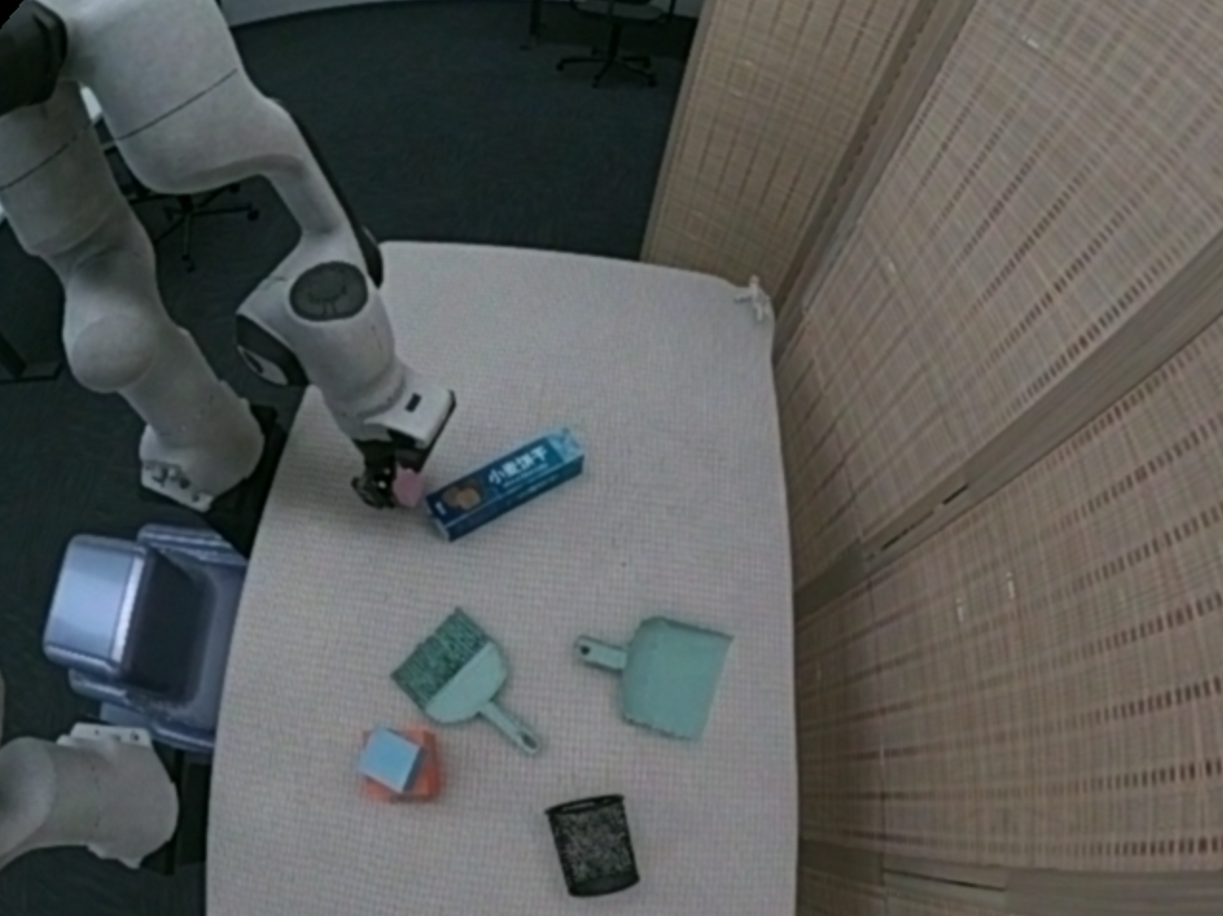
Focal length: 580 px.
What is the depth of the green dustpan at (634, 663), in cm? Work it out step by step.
True size ≈ 18.6 cm
Opposite edges: (573, 645), (716, 689)
Size in pixels = √((716 - 573)² + (689 - 645)²) = 150 px
Depth = focal length · true size / size in pixels = 580 · 18.6 / 150 = 71.9 cm
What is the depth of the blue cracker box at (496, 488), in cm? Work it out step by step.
True size ≈ 21.1 cm
Opposite edges: (435, 520), (580, 446)
Size in pixels = √((580 - 435)² + (520 - 446)²) = 163 px
Depth = focal length · true size / size in pixels = 580 · 21.1 / 163 = 75.1 cm
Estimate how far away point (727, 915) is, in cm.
59.1
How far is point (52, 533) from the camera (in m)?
1.16
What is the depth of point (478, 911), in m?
0.54
